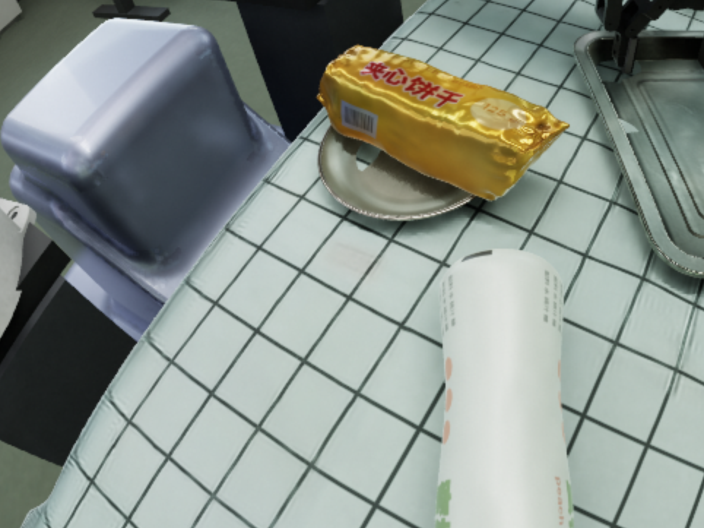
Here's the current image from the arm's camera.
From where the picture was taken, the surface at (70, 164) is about 42.7 cm away.
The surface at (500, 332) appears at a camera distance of 22.2 cm.
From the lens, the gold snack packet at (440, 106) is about 30.3 cm away.
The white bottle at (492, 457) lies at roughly 19.5 cm from the camera.
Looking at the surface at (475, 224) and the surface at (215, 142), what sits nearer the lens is the surface at (475, 224).
